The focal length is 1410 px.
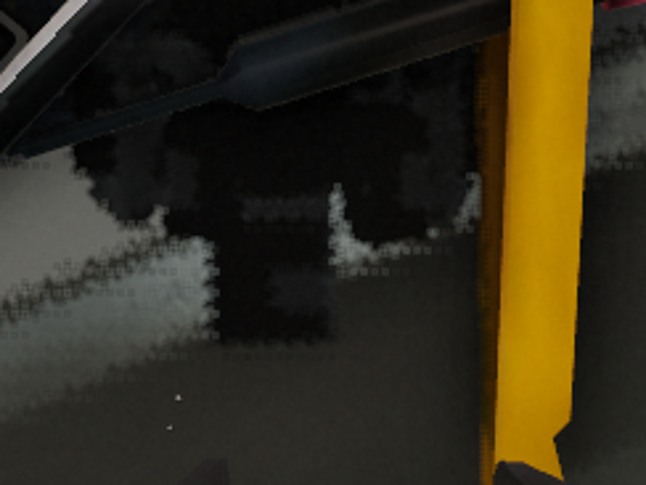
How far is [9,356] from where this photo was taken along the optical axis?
0.156 meters

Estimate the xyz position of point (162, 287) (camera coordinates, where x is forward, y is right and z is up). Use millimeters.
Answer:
(155, -18, -5)

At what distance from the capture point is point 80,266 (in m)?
0.154

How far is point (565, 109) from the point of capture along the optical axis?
142mm

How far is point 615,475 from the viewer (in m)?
0.163

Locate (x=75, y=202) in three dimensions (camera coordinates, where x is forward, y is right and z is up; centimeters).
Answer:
(15.2, -2.7, 0.4)

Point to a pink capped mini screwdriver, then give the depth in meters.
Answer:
(448,17), 0.142 meters

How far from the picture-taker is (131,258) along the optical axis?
15.4 centimetres

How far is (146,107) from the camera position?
14.6 centimetres

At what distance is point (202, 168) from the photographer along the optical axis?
0.500 ft

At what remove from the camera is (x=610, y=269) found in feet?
0.517
